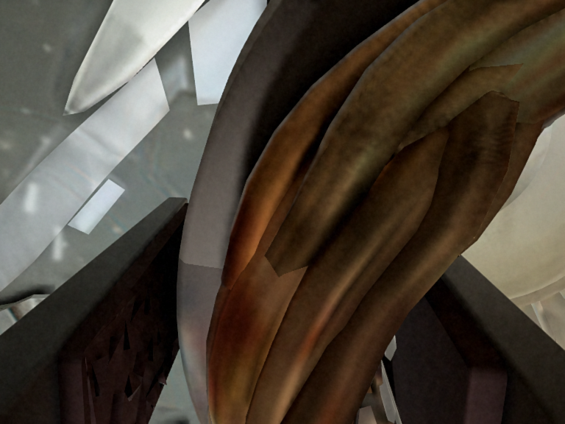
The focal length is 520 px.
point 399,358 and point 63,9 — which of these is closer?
point 399,358

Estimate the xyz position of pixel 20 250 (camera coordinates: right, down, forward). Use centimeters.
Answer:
(-12.2, 1.8, 24.4)

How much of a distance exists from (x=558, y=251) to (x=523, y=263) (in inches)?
0.40

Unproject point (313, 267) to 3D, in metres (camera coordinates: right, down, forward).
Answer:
(0.003, 0.005, 0.043)

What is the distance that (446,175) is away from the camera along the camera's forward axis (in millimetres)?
39

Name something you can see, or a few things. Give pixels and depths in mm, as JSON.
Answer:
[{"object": "white rectangular scrap", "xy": [93, 207], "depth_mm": 234}, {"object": "large steel scissors", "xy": [100, 74], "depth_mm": 205}]

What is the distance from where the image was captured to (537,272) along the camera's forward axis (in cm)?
14.8

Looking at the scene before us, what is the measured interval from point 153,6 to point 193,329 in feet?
0.522

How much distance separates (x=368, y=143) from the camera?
1.52 inches

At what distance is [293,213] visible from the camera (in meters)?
0.043

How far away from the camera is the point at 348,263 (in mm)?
41

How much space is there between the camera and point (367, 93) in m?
0.039

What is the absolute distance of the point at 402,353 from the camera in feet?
0.217

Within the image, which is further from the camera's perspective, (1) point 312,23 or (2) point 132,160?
(2) point 132,160

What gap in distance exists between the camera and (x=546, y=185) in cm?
16.5

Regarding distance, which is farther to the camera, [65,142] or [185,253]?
[65,142]

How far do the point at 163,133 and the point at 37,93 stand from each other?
53mm

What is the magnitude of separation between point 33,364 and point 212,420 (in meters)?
0.022
